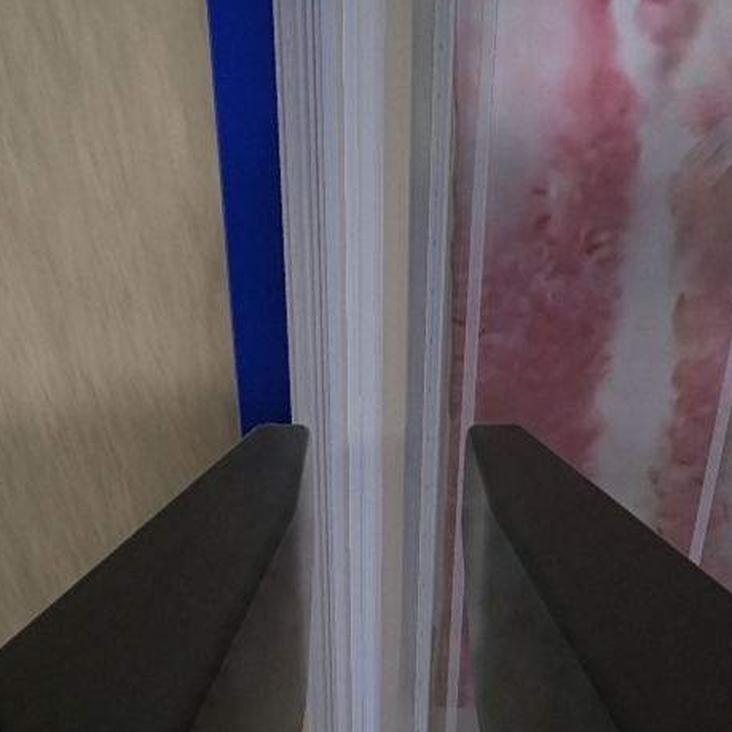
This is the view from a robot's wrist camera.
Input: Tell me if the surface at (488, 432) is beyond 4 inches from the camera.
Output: no
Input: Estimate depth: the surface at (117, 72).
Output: 5.3 inches
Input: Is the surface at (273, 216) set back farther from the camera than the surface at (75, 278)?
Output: no
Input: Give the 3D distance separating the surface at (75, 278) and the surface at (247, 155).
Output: 1.8 inches
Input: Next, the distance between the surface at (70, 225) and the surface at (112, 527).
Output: 2.2 inches
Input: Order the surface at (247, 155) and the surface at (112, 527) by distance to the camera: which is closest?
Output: the surface at (247, 155)
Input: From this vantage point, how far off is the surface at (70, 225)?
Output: 5.7 inches
